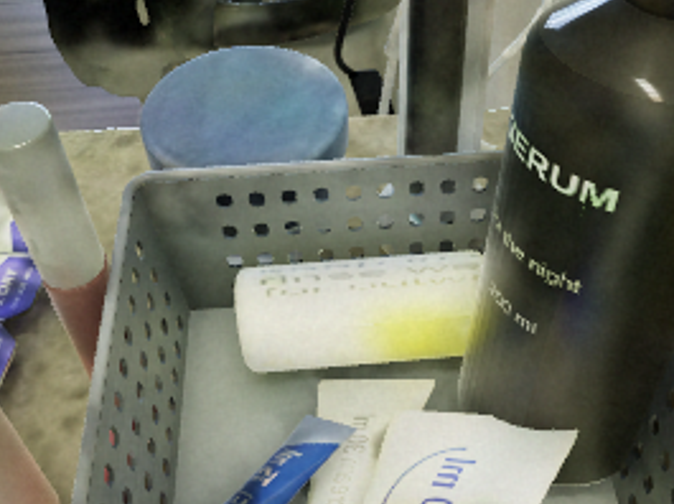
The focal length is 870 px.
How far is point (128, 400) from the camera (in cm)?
23.0
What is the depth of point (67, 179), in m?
0.207
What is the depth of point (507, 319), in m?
0.222
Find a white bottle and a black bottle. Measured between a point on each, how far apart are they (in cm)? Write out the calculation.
White bottle: pixel (380, 294), depth ≈ 26.6 cm
Black bottle: pixel (621, 128), depth ≈ 17.4 cm
Difference across the image ≈ 6.5 cm
Depth difference = 26.6 - 17.4 = 9.2 cm
Distance = sqrt(difference across the image^2 + depth difference^2) = sqrt(6.5^2 + 9.2^2) = 11.3 cm
